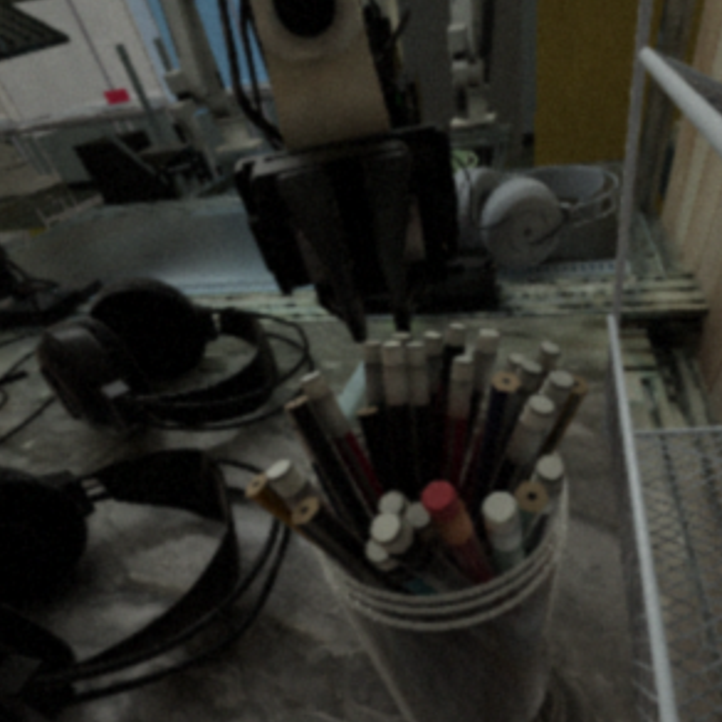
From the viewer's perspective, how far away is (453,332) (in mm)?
156

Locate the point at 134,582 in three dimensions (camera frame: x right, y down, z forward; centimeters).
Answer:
(-14.4, 16.5, 32.4)

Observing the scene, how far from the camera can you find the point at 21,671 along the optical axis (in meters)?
0.217

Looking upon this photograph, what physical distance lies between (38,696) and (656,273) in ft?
2.111

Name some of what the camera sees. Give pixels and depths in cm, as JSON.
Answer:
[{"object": "clear pencil jar", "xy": [456, 671], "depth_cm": 12.3}, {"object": "black headphones", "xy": [142, 347], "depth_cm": 54.4}]

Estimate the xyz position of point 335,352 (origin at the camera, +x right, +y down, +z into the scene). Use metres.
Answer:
(-0.007, 0.013, 0.530)

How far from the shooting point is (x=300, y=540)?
1.037 feet

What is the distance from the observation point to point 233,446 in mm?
429

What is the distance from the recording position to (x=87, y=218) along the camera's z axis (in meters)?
1.301

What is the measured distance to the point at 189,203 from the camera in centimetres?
123.9

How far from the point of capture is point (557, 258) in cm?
60.9

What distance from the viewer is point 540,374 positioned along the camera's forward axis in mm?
127
